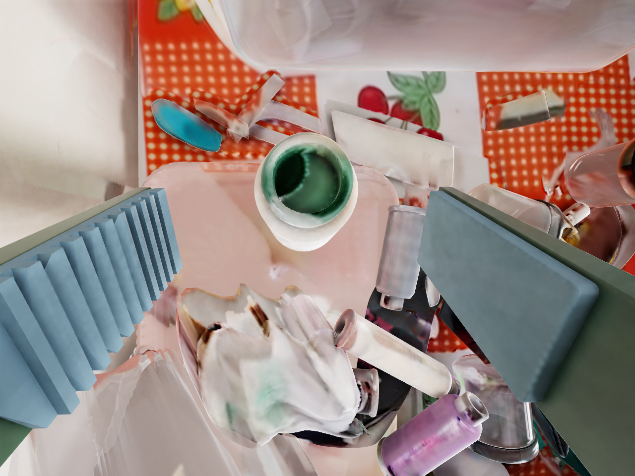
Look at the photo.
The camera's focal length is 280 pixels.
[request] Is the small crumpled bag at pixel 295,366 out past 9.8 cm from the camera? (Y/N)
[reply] Y
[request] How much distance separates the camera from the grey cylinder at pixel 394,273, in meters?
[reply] Close to 0.166 m.
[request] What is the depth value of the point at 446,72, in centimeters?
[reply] Estimated at 19.5 cm.
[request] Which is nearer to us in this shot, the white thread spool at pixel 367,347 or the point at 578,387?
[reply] The point at 578,387 is the nearer one.
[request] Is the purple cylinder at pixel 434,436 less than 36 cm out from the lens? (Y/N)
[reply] Y
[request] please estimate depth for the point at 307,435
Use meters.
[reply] It's roughly 0.172 m from the lens.
